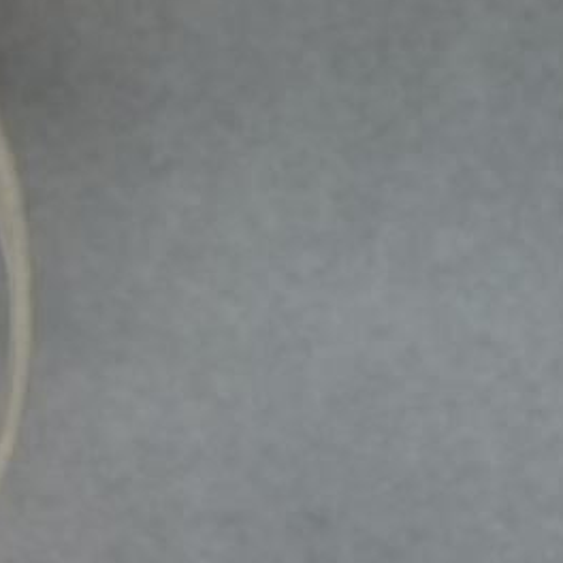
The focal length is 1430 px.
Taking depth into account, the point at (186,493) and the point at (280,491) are 3 centimeters apart.
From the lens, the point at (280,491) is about 43 centimeters away.
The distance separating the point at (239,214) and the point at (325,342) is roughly 4 centimeters.
